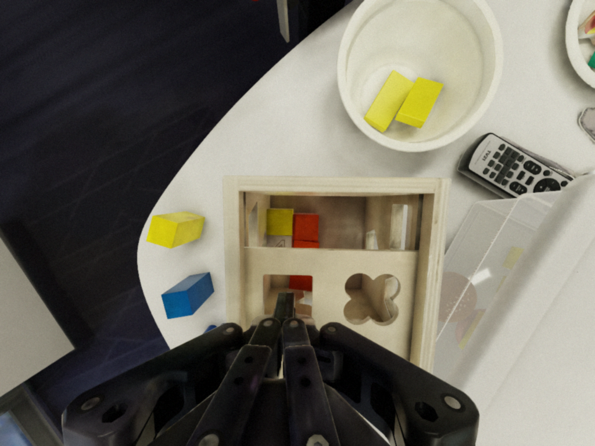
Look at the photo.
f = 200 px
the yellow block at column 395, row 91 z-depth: 23.5 cm
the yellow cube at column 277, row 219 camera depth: 22.6 cm
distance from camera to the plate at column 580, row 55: 22.6 cm
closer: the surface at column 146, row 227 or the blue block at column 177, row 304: the blue block at column 177, row 304
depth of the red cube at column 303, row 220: 22.6 cm
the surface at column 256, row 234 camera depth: 18.3 cm
